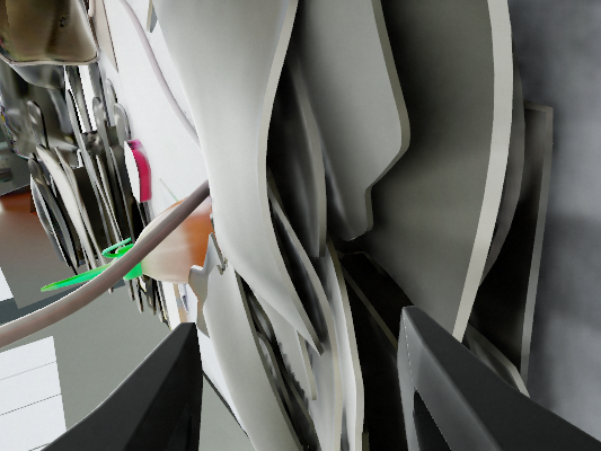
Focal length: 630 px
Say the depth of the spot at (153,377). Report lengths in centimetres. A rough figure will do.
9 centimetres
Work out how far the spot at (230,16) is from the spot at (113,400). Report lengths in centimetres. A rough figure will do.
16 centimetres
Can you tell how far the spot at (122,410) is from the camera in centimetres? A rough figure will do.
8 centimetres
